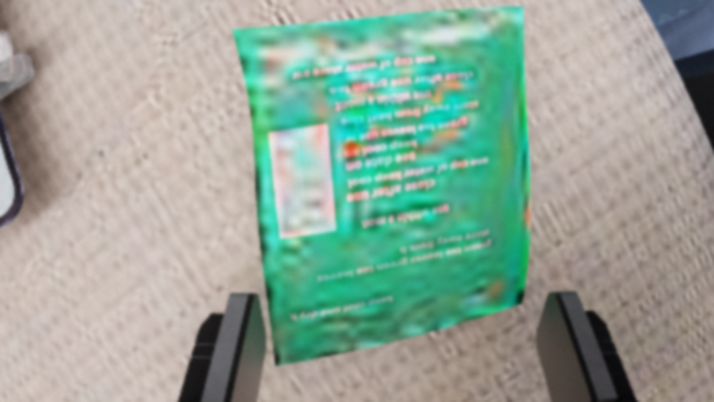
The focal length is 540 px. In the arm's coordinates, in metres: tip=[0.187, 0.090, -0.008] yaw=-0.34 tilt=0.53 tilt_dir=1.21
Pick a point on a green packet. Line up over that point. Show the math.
Green packet: pixel (347, 140)
Where the gripper would land: (401, 298)
Gap right in the picture ~ -0.016 m
Gap up in the picture ~ 0.045 m
Picture right, in the arm's axes = (cos(yaw), sin(yaw)) = (cos(-0.34), sin(-0.34)) = (0.943, -0.333)
Picture up, in the arm's axes = (-sin(yaw), cos(yaw)) = (0.333, 0.943)
Move = gap right * picture right + gap up * picture up = -0.016 * (0.943, -0.333) + 0.045 * (0.333, 0.943) = (0.000, 0.048) m
Target = tip + move = (0.187, 0.090) + (0.000, 0.048) = (0.187, 0.138) m
Length of the move = sqrt(0.000**2 + 0.048**2) = 0.048 m
Lined up before moving (within 0.02 m)? 0.048 >= 0.02, so no
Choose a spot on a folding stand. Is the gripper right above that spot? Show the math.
Folding stand: pixel (17, 69)
Where the gripper would land: (401, 298)
Gap right in the picture ~ -0.169 m
Gap up in the picture ~ 0.089 m
Picture right, in the arm's axes = (cos(yaw), sin(yaw)) = (cos(-0.34), sin(-0.34)) = (0.943, -0.333)
Picture up, in the arm's axes = (-sin(yaw), cos(yaw)) = (0.333, 0.943)
Move = gap right * picture right + gap up * picture up = -0.169 * (0.943, -0.333) + 0.089 * (0.333, 0.943) = (-0.130, 0.140) m
Target = tip + move = (0.187, 0.090) + (-0.130, 0.140) = (0.057, 0.230) m
Length of the move = sqrt((-0.130)**2 + 0.140**2) = 0.191 m
Lined up (within 0.02 m)? 0.191 >= 0.02, so no
